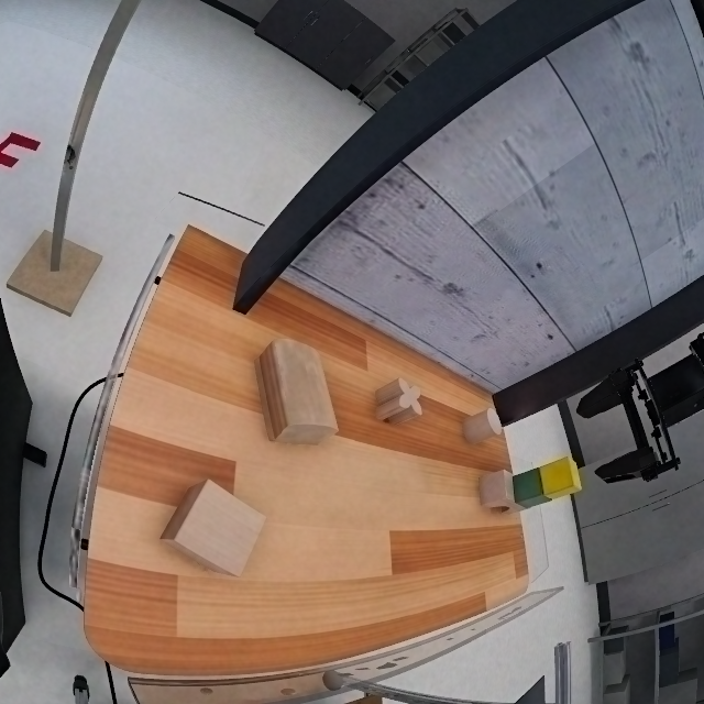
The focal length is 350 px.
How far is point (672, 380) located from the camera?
168 mm

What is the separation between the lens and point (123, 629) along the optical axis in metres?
0.09

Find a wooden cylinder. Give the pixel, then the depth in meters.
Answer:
[491,421], 0.309 meters

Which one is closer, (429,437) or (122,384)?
(122,384)

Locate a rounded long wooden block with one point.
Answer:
[294, 380]

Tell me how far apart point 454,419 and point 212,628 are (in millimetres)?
274

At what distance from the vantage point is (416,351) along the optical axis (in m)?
0.33

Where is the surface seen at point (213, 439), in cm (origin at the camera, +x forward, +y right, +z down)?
(16.0, -6.9, 4.3)

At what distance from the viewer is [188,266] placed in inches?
7.69

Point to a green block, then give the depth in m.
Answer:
(528, 494), 0.268 m

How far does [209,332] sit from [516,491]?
288 millimetres

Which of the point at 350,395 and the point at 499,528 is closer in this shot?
the point at 350,395

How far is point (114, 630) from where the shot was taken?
83 millimetres

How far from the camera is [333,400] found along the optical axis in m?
0.23

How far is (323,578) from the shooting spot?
0.523 feet

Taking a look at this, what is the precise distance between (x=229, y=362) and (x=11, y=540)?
52.4 centimetres

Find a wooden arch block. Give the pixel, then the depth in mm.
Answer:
(495, 487), 285 mm

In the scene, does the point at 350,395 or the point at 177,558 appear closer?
the point at 177,558

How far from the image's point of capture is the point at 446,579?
8.47 inches

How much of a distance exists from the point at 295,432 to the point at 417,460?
121mm

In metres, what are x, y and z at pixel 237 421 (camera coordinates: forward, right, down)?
(0.173, -0.060, 0.037)

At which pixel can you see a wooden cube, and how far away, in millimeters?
(209, 513), 115 millimeters

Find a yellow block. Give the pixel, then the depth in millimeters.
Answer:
[558, 484], 249 millimeters
